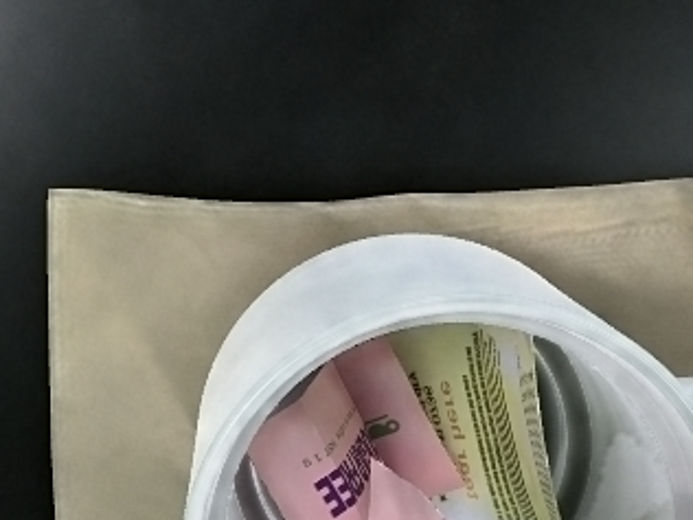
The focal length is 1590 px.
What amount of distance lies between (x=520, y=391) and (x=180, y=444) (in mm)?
90

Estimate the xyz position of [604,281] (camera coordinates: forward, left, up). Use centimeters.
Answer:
(35.9, -5.7, -0.5)

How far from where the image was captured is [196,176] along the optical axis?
354 millimetres

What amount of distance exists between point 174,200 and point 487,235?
69 millimetres

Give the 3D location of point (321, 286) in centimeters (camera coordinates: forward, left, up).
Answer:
(28.7, 0.5, -0.5)

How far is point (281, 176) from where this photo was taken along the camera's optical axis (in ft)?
1.166

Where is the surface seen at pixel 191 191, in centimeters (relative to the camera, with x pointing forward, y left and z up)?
(35.5, 3.4, 1.5)

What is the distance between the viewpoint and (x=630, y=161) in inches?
14.16

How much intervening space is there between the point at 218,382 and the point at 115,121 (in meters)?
0.085

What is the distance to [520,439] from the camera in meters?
0.312

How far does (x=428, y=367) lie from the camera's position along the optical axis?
32.9 cm

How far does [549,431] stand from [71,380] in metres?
0.106

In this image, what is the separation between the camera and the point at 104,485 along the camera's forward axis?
0.360 metres

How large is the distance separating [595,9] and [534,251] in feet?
0.176

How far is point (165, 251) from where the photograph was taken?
34.9 cm

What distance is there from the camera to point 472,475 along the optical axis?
0.330m

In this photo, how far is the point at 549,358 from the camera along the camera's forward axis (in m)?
0.326
